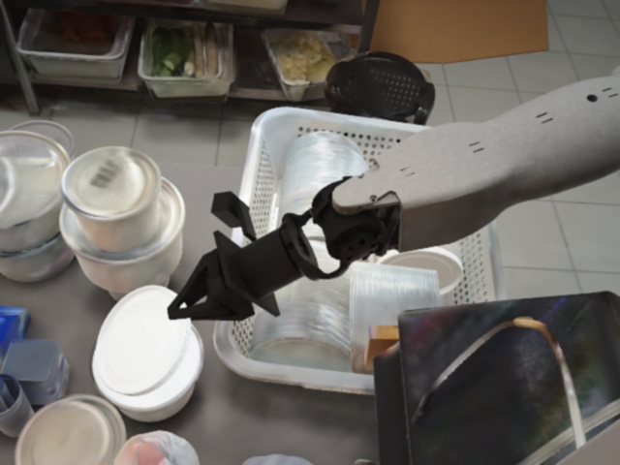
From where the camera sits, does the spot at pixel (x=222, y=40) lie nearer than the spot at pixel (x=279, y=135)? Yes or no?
No.

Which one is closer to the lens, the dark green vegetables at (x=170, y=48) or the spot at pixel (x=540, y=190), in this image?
The spot at pixel (x=540, y=190).

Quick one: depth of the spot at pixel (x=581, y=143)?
600 mm.

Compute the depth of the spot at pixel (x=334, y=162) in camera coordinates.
861 mm.

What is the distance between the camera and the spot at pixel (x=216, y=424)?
758 mm.

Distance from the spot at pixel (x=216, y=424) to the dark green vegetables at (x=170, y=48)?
1541 mm.

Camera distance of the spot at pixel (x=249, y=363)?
688 mm.

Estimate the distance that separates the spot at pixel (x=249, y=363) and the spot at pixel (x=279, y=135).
401 mm.

